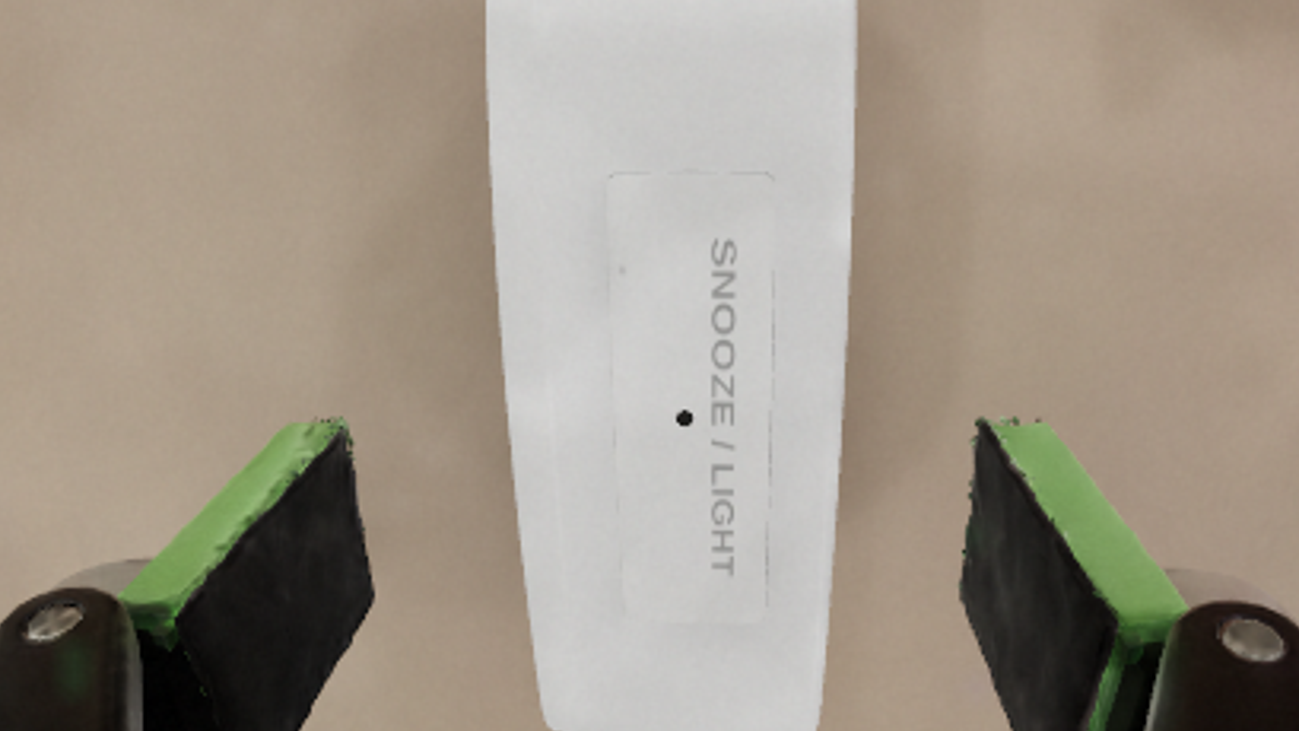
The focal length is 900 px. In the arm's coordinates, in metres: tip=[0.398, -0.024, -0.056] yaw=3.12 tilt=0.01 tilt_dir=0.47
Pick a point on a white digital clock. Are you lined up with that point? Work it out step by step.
White digital clock: at (598, 119)
Going straight down, the gripper lands at: (670, 429)
Gap right in the image ≈ -0.009 m
Gap up in the image ≈ 0.041 m
Image right, in the arm's axes = (cos(yaw), sin(yaw)) = (cos(3.12), sin(3.12)) = (-1.000, 0.022)
Image up, in the arm's axes = (-sin(yaw), cos(yaw)) = (-0.022, -1.000)
Move = gap right × image right + gap up × image up = -0.009 × (-1.000, 0.022) + 0.041 × (-0.022, -1.000) = (0.008, -0.041) m
Goal = tip + move = (0.398, -0.024) + (0.008, -0.041) = (0.406, -0.065) m
Distance to move = √(0.008² + (-0.041)²) = 0.042 m
Lined up (within 0.02 m)? 0.042 ≥ 0.02, so no
